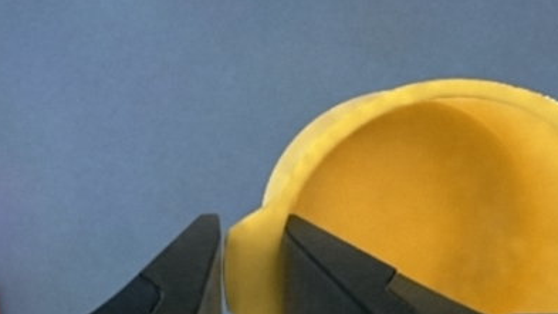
Distance from point (298, 277) to point (513, 139) (cm)? -> 6.3
Quick one: depth of point (550, 257) (cm)? -> 12.7
Please report the distance between the lens and point (389, 307). Give it in cm. -> 6.7
Quick one: depth of point (23, 57) (cm)? -> 22.1
What's the depth of point (436, 27) in this frame (cm)? -> 24.5
Between point (6, 242) and point (513, 139), what's closest to the camera? -> point (513, 139)
how far away is point (6, 242) from point (389, 307)
Give it in cm. -> 22.2
